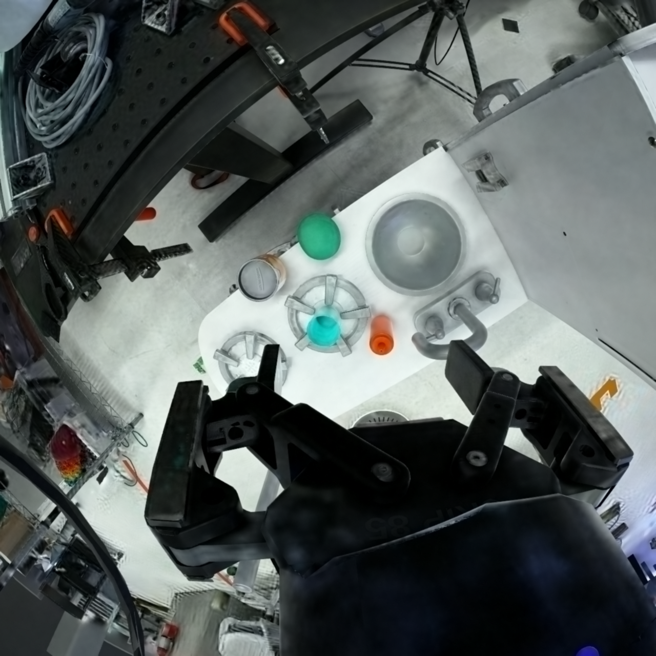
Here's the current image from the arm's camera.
**What up/down adjustment of the end effector, in its own frame, centers it on the green ball? Answer in millimetres.**
33 up

**Distance-wise, which is closer to the fingertips: the grey sink basin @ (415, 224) or the coiled grey cable @ (97, 54)?**
coiled grey cable

**What's the forward offset of the teal cup from the fingertips along the tool axis? Answer in millimetres. Number only.**
310

**fingertips—the grey faucet @ (476, 343) distance? Answer in millimetres. Number only.**
254

**I'm the arm. In my wrist camera, how far is the point at (490, 96) above or below where I'm pointing? Answer in millimetres.**
207 up

**In the direction the gripper is pointing, how far off is the green ball? Answer in millimetres. Number only.**
303

**Give the distance from the end effector fingertips to the point at (378, 382). Answer in millimetres. Number only.**
420

**how far left right up down to get on the point at (600, 137)
Answer in millimetres.**
162 right and 140 up

